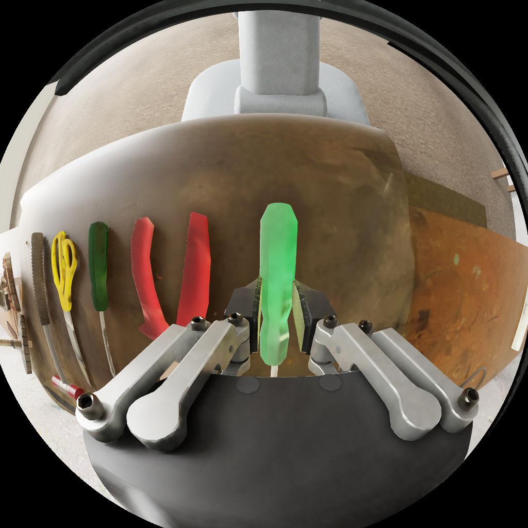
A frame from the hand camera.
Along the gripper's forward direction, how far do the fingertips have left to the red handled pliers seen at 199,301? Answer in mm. 16 millimeters.
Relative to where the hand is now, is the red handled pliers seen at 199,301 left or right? Left.
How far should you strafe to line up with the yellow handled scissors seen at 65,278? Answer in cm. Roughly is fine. Left by 28 centimeters.
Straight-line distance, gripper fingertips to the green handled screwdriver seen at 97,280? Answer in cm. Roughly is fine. 18 centimeters.
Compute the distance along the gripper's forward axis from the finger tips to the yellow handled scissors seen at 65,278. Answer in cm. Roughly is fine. 2 centimeters.
